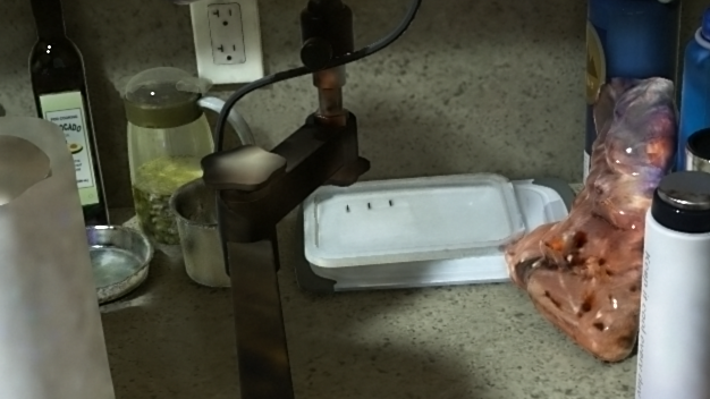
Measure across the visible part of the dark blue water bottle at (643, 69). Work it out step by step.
True size ≈ 9.3 cm
Edges: (586, 66), (676, 71)
Apparent size = sqrt((676 - 586)^2 + (71 - 66)^2) = 90 px
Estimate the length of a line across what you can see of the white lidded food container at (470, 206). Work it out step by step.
True size ≈ 23.0 cm
Edges: (304, 228), (519, 210)
Apparent size = sqrt((519 - 304)^2 + (228 - 210)^2) = 216 px
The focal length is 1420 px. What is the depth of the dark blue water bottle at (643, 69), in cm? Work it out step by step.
Distance = focal length * true size / apparent size = 1420 * 9.3 / 90 = 146.7 cm
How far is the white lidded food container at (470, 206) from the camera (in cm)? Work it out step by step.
Distance = focal length * true size / apparent size = 1420 * 23.0 / 216 = 151.2 cm
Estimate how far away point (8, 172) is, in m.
1.059
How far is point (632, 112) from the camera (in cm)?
139.1
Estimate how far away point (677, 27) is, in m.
1.430
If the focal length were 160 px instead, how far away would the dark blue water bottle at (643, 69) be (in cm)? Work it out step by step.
Distance = focal length * true size / apparent size = 160 * 9.3 / 90 = 16.5 cm
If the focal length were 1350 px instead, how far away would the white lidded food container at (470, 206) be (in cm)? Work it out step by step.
Distance = focal length * true size / apparent size = 1350 * 23.0 / 216 = 143.8 cm
